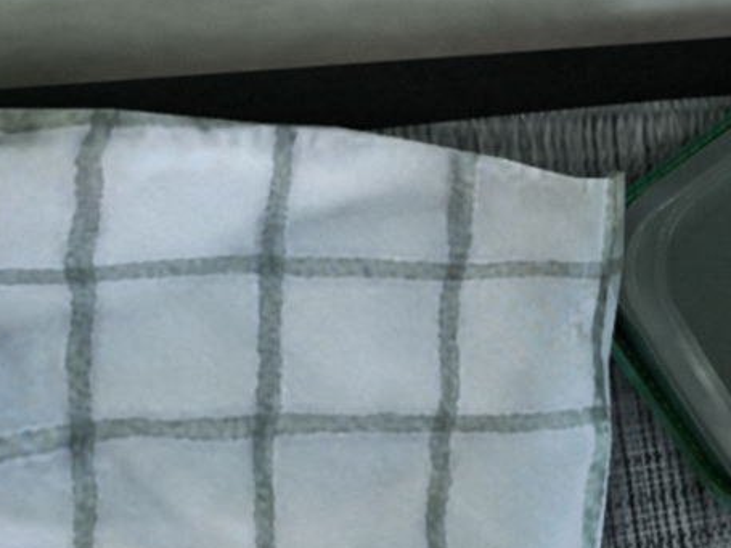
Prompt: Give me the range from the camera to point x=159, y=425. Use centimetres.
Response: 22.6 centimetres

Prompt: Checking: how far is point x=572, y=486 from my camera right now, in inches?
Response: 9.4 inches

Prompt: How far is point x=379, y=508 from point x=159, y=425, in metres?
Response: 0.053 metres

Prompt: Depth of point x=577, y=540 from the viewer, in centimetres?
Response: 24.0 centimetres

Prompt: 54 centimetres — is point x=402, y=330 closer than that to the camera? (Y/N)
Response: Y

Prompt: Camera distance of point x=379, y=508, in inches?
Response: 9.2 inches

